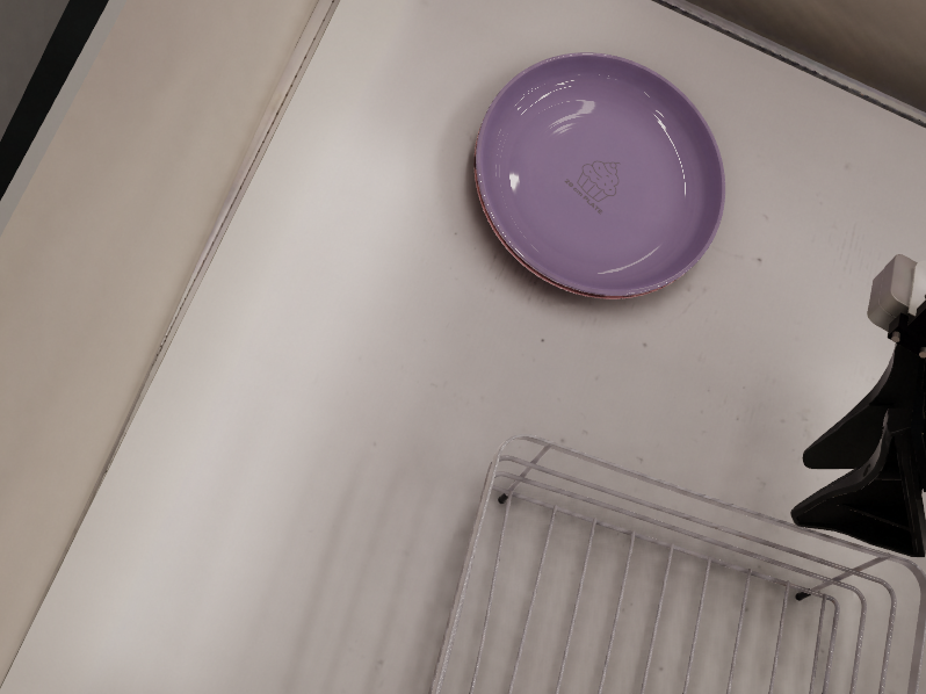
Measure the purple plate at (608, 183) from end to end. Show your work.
Physical size ≈ 19.9 cm
Endpoints: (508, 81), (692, 266)
Size in pixels = √((692 - 508)² + (266 - 81)²) = 261 px
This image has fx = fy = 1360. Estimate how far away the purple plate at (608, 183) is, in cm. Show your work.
Depth = focal length × physical size / size in pixels = 1360 × 19.9 / 261 = 103.7 cm
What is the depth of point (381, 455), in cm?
96.3
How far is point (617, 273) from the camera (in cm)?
102.7
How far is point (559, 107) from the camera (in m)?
1.064
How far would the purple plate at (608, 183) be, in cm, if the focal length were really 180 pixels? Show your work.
Depth = focal length × physical size / size in pixels = 180 × 19.9 / 261 = 13.7 cm
